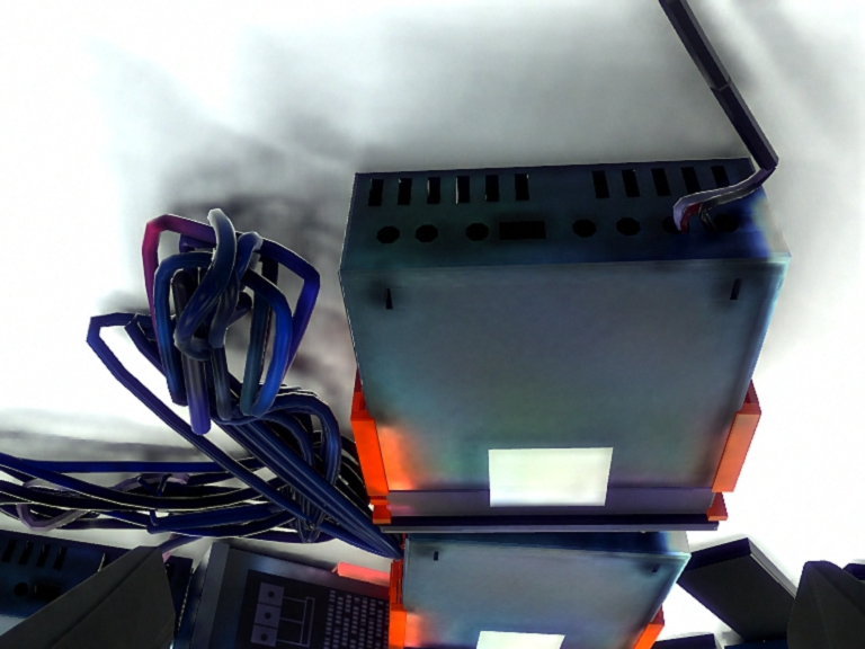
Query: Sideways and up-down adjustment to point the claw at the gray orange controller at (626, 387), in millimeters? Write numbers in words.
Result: twenty-eight millimetres right / one millimetre up
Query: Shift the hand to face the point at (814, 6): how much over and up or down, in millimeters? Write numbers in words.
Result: fifty-one millimetres right / sixty-six millimetres up
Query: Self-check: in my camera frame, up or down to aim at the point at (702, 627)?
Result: down
